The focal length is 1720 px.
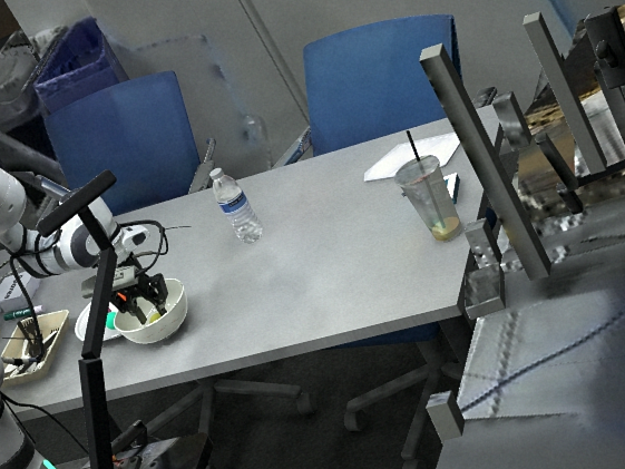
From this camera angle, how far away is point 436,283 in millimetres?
3436

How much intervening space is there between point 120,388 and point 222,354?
0.823 feet

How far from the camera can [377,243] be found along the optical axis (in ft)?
12.043

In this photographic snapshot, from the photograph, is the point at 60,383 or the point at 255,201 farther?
the point at 255,201

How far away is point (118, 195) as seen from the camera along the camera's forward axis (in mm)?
4758

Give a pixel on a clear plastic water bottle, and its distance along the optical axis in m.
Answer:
(234, 202), 3.864 m

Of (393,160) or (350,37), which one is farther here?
(350,37)

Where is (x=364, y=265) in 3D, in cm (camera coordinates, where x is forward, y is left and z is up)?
(361.9, -11.0, -6.6)

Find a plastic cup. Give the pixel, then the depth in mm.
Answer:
(439, 221), 3517 mm

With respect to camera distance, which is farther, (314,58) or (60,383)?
(314,58)

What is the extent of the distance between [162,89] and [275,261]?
1024mm

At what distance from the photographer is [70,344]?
393.5 cm

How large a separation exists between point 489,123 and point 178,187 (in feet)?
3.698

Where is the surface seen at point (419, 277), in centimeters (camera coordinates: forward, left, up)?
(348.1, -21.7, -8.8)

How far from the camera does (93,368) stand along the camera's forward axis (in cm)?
281.3

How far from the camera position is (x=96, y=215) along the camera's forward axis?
11.740 ft

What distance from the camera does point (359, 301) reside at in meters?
3.514

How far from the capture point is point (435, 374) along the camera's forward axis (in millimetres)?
4306

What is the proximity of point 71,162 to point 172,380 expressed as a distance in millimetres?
1312
